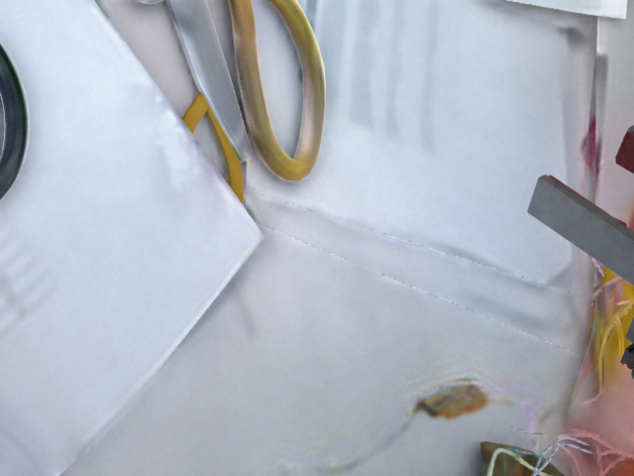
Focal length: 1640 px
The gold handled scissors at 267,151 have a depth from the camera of 30.1 in.
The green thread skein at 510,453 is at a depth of 30.7 in.
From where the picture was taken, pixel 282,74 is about 31.3 in away.
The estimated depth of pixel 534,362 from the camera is 33.5 in.
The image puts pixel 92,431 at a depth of 26.7 in.
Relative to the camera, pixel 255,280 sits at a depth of 29.7 in.
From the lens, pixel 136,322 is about 27.7 in away.
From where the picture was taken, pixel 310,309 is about 30.3 in away.
